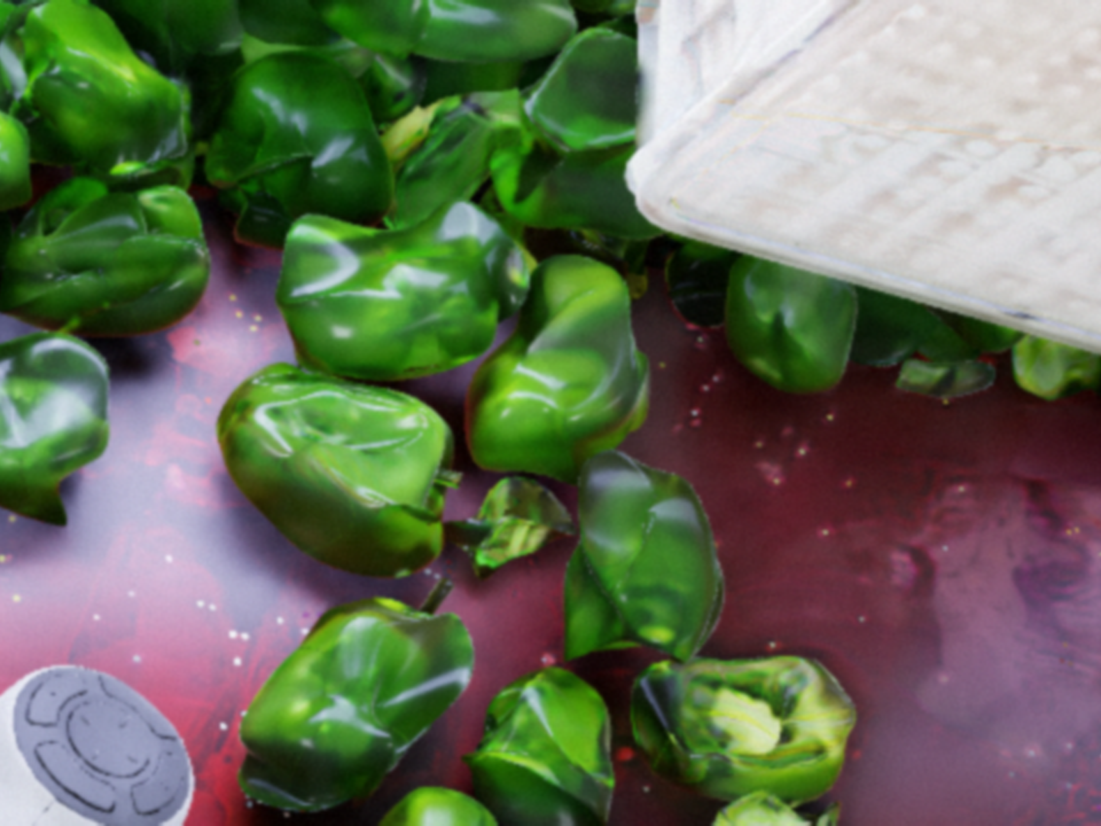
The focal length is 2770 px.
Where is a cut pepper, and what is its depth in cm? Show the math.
Pixel: (712, 719)
Endpoints: (633, 731), (850, 731)
Size in pixels = 850 - 633 = 217 px
Real size ≈ 11.4 cm
Depth = focal length · real size / size in pixels = 2770 · 11.4 / 217 = 145.5 cm
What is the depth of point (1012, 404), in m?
1.571
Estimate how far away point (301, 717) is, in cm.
127.7
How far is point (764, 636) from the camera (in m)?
1.445
